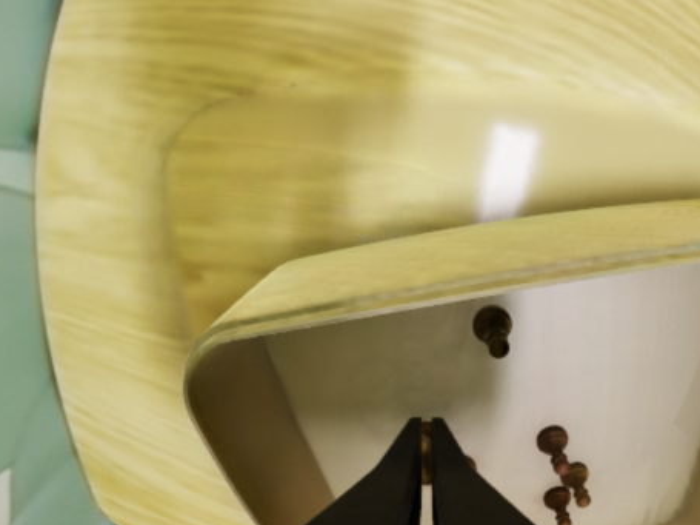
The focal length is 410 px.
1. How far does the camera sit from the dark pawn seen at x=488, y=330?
119mm
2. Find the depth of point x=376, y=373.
141mm
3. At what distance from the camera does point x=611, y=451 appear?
134mm
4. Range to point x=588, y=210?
110mm
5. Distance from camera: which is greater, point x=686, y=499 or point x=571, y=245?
Point x=686, y=499
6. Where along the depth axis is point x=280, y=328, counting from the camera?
82mm
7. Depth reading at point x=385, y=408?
145mm
